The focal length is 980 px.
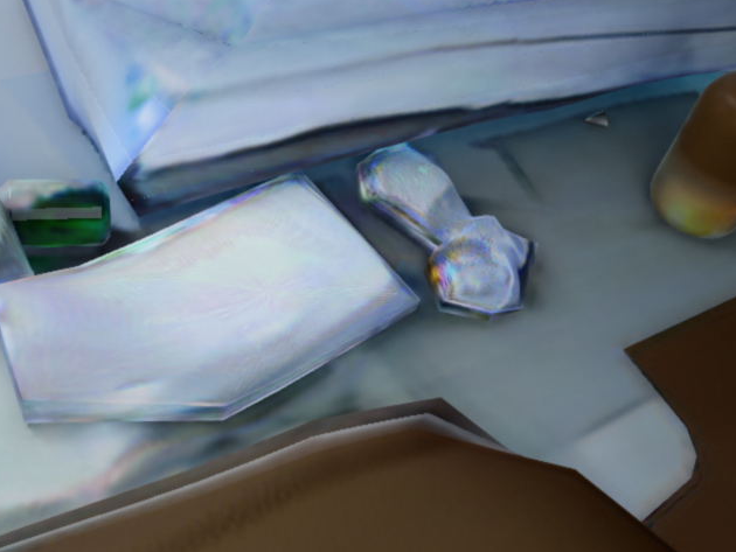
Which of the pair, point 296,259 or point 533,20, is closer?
point 296,259

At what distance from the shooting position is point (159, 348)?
0.48 metres

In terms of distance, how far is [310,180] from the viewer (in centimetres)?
61.7

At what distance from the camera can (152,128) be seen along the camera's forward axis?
533 millimetres

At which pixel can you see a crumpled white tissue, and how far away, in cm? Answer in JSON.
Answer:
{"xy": [415, 186], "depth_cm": 61.7}

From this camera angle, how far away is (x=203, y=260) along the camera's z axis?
1.723ft

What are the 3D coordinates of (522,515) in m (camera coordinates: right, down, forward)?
(0.065, 0.101, 0.412)

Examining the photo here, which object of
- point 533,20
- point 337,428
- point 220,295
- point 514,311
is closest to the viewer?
point 337,428

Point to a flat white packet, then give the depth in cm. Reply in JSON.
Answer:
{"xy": [237, 287], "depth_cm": 51.7}

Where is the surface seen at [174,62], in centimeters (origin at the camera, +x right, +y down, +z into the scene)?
(-10.6, -11.8, 53.9)

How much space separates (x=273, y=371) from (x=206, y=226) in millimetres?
98

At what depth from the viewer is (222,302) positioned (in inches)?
19.95

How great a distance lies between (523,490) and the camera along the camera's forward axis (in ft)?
1.38

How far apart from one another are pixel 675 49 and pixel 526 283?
243 mm

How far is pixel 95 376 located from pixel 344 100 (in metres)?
0.23

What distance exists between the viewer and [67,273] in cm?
51.3

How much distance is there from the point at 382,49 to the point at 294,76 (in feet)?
0.20

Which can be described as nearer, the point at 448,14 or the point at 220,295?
the point at 220,295

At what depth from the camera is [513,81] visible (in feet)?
2.14
